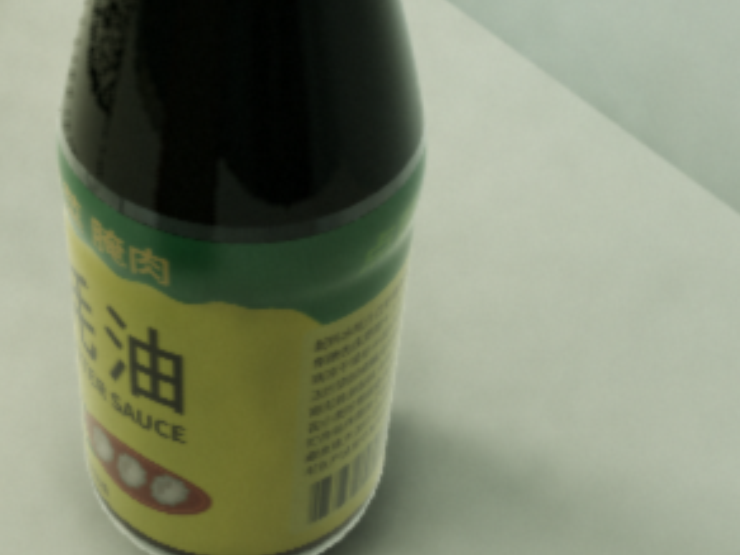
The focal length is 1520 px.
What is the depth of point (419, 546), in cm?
27.8
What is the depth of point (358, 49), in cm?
20.0
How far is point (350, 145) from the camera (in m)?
0.206
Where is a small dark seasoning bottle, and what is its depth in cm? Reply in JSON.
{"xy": [239, 54], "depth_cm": 19.4}
